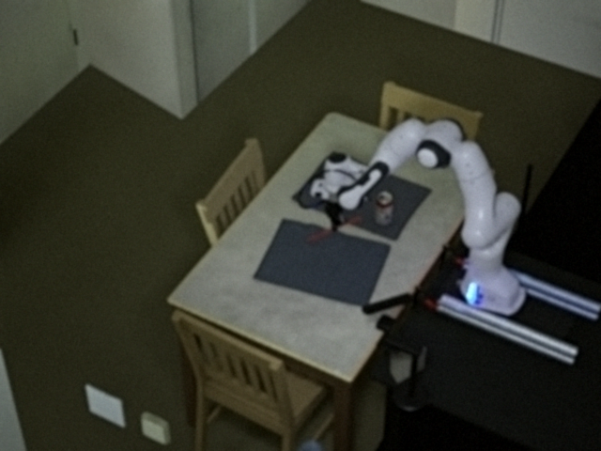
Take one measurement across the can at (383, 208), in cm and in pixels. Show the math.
Physical size ≈ 12.6 cm
Opposite edges: (383, 225), (385, 192)
Size in the image = sqrt((385 - 383)^2 + (225 - 192)^2) = 33 px
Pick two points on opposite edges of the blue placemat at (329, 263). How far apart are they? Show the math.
Physical size ≈ 42.8 cm
Opposite edges: (268, 247), (379, 277)
Size in the image = sqrt((379 - 268)^2 + (277 - 247)^2) = 115 px
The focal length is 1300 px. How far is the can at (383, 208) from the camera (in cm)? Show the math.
Depth = focal length * physical size / size in the image = 1300 * 12.6 / 33 = 496.4 cm
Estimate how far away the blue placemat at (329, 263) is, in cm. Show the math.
Depth = focal length * physical size / size in the image = 1300 * 42.8 / 115 = 483.8 cm
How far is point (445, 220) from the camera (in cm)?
493.5
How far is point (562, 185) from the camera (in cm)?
615.7
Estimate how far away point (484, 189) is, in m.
4.303
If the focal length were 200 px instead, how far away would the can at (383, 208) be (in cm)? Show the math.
Depth = focal length * physical size / size in the image = 200 * 12.6 / 33 = 76.4 cm
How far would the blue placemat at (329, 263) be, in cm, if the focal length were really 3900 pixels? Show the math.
Depth = focal length * physical size / size in the image = 3900 * 42.8 / 115 = 1451.5 cm
